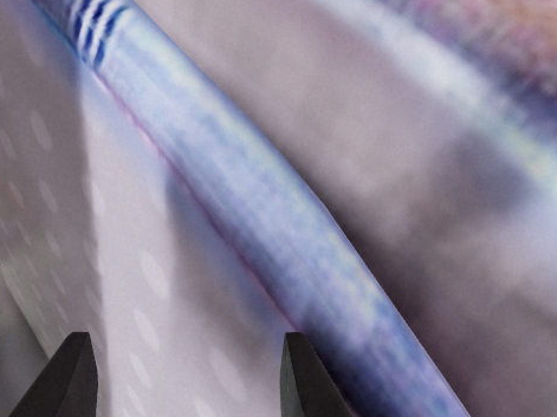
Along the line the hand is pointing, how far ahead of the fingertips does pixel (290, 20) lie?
2.7 cm
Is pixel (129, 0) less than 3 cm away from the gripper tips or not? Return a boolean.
false
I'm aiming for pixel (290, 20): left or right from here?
right
